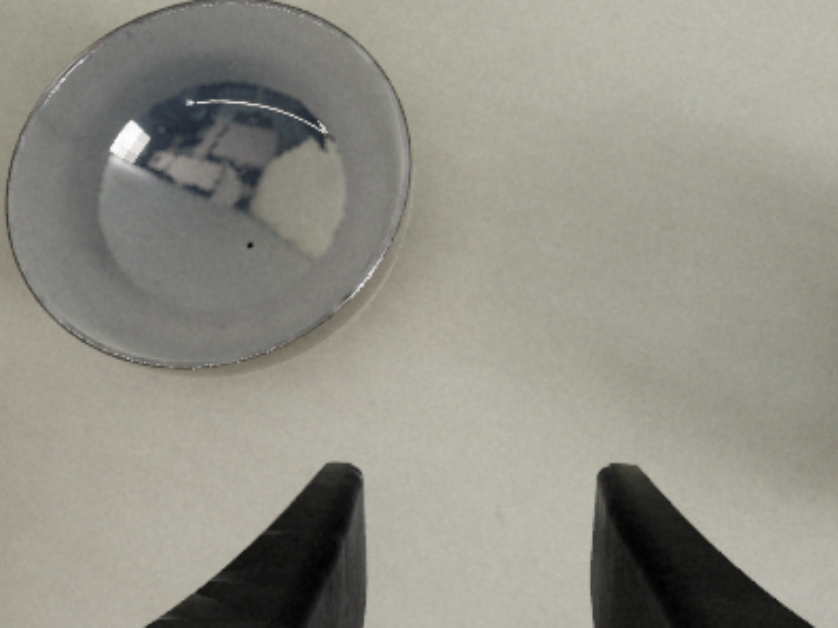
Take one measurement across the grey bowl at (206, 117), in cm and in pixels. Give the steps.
True size ≈ 14.2 cm
Opposite edges: (6, 188), (412, 188)
Apparent size = 412 − 6 = 406 px
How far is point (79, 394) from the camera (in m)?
0.35
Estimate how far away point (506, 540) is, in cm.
32.7
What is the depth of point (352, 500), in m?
0.11
